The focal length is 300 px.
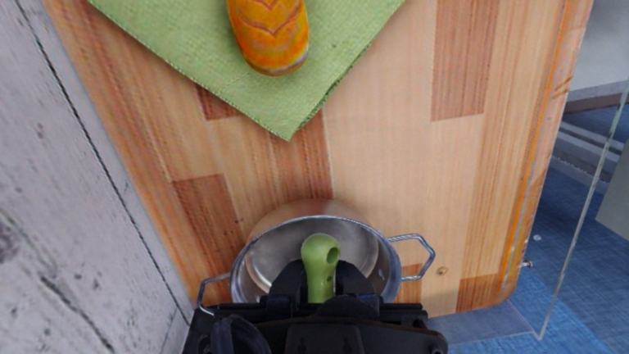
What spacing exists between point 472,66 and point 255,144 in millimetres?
122

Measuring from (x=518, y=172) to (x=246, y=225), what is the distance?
17.8 centimetres

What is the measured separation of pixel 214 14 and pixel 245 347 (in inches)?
5.51

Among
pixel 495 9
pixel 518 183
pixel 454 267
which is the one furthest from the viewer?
pixel 454 267

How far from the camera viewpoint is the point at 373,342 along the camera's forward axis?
0.122 m

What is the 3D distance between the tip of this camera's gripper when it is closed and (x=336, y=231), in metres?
0.031

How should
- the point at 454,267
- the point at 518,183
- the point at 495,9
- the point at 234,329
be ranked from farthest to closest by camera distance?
the point at 454,267
the point at 518,183
the point at 495,9
the point at 234,329

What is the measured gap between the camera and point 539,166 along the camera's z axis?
190mm

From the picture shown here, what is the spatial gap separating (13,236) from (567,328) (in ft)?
1.379

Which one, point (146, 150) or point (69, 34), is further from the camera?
point (146, 150)

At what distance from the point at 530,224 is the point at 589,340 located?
6.84 inches

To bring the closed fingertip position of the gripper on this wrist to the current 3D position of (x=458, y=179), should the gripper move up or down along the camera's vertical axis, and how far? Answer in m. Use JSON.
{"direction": "up", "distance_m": 0.063}

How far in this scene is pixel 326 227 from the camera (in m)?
0.193

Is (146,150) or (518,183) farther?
(518,183)

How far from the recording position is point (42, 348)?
99 millimetres

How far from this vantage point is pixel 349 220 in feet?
0.503

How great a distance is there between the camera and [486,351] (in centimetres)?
28.4

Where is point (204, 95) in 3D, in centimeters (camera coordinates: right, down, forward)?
(-5.5, -4.1, 14.7)

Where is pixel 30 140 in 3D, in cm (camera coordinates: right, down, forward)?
(-10.3, -1.3, 10.8)

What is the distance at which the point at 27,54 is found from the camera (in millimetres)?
112

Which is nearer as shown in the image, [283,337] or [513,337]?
[283,337]

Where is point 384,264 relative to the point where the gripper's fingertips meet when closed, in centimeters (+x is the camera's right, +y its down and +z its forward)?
(4.1, -0.8, 0.3)

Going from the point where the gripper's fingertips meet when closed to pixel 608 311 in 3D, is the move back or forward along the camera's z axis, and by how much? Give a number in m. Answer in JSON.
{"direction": "forward", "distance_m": 0.114}

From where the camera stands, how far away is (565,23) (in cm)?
15.0

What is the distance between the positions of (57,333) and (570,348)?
0.387m

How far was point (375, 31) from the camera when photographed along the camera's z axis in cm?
13.4

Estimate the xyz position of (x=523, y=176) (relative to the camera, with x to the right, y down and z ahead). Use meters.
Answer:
(0.136, 0.000, 0.192)
